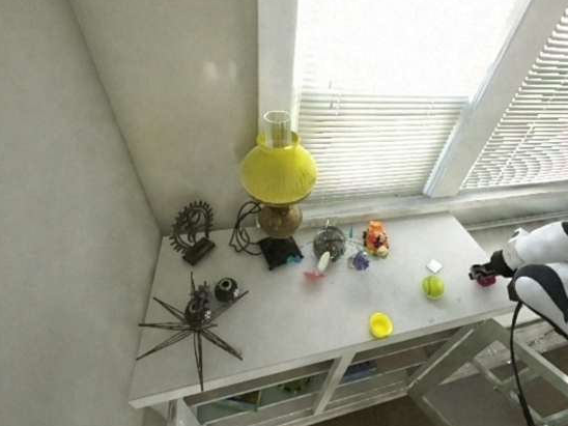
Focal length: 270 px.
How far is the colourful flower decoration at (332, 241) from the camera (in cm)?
91.4
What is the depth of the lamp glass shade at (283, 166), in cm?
69.1
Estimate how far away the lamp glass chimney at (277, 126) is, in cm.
67.1
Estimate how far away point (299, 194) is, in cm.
65.4
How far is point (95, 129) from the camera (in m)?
0.551
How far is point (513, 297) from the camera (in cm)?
66.5
